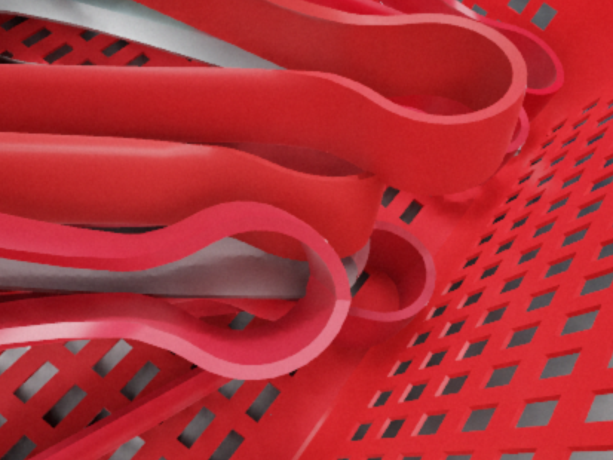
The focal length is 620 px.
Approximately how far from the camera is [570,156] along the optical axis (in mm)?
194

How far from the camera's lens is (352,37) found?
14.3cm

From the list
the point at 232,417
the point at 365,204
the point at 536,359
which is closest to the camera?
the point at 536,359

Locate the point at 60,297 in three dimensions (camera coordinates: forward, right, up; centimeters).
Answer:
(12.5, -4.9, -1.4)

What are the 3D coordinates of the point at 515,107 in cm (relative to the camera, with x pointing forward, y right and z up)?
(12.3, 4.2, 2.5)

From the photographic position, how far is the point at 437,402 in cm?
13.7

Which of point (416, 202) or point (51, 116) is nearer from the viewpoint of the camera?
point (51, 116)

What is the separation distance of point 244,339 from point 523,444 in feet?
0.196

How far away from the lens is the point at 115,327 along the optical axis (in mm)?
109

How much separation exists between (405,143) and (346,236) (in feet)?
0.093

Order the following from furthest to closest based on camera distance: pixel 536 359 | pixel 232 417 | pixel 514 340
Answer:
pixel 514 340, pixel 232 417, pixel 536 359

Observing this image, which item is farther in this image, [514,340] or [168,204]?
[514,340]

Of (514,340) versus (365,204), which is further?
(514,340)

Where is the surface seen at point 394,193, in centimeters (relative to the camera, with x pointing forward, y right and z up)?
(22.1, 3.2, 1.3)

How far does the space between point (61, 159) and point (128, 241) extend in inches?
1.11

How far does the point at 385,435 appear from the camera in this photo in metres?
0.177

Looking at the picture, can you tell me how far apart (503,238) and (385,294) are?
0.041m

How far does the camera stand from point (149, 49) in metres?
0.223

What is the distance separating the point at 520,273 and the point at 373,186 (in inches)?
1.89

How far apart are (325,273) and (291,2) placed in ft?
0.214

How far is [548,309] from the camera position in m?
0.130

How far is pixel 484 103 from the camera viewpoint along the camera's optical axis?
0.478 feet

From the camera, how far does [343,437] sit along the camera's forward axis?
163mm
